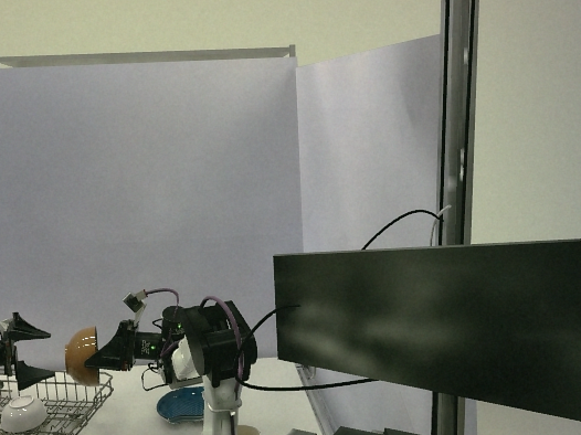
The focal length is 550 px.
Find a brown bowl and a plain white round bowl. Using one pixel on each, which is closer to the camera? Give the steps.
Brown bowl: at (80, 341), depth ≈ 117.0 cm
Plain white round bowl: at (14, 420), depth ≈ 136.2 cm
Comparison: 117.0 < 136.2
Answer: brown bowl
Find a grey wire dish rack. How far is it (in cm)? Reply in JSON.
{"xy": [71, 415], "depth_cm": 142.9}
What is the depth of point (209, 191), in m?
1.666
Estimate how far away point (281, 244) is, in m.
1.707
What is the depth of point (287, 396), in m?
1.507
